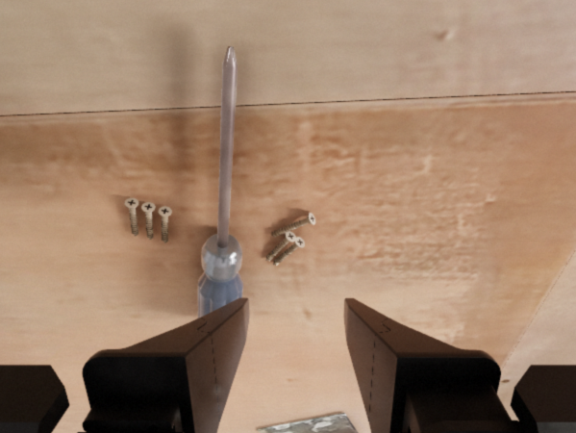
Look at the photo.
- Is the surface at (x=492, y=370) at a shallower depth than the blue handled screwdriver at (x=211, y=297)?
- yep
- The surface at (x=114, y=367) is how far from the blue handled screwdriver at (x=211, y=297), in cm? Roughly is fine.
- roughly 13 cm
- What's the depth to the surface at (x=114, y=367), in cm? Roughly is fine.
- roughly 12 cm
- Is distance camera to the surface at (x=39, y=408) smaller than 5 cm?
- nope
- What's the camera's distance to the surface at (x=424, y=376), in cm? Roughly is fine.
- roughly 11 cm
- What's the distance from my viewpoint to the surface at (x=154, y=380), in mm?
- roughly 118 mm
